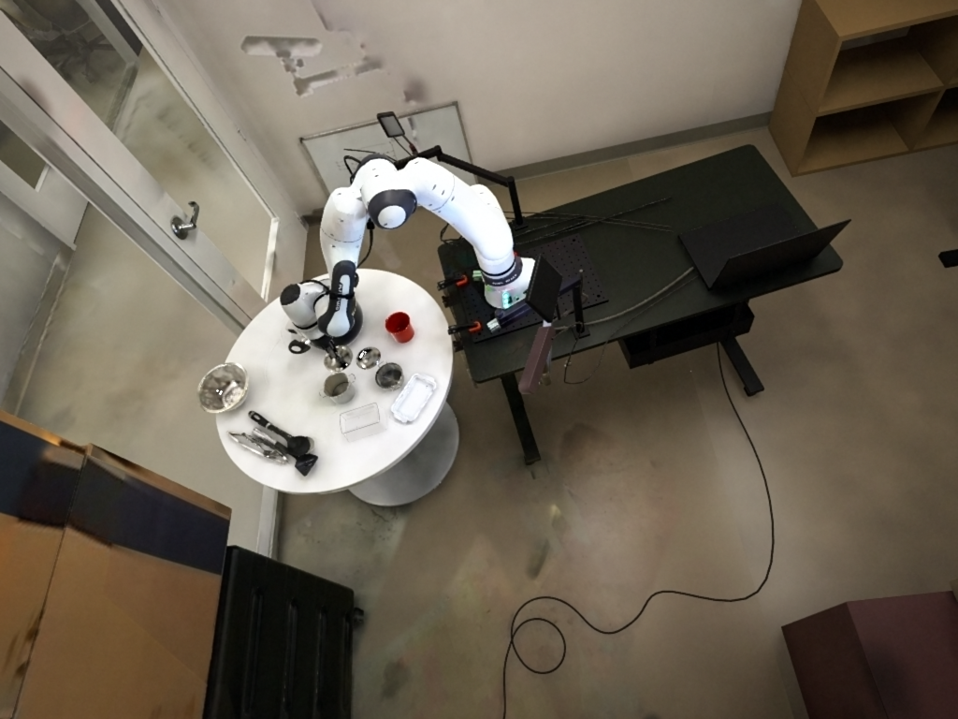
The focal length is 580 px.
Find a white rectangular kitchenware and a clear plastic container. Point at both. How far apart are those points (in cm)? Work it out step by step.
White rectangular kitchenware: at (410, 398), depth ≈ 199.7 cm
Clear plastic container: at (354, 428), depth ≈ 191.5 cm
Gap in the image plane ≈ 19.8 cm
Depth gap = 199.7 - 191.5 = 8.2 cm
Straight-line distance = sqrt(gap in the image plane^2 + depth gap^2) = sqrt(19.8^2 + 8.2^2) = 21.4 cm
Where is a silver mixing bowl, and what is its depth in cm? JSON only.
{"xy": [226, 394], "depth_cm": 217.0}
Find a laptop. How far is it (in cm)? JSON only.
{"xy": [757, 243], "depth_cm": 186.3}
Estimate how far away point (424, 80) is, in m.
2.82
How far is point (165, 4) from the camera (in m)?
2.43
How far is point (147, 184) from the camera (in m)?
2.14
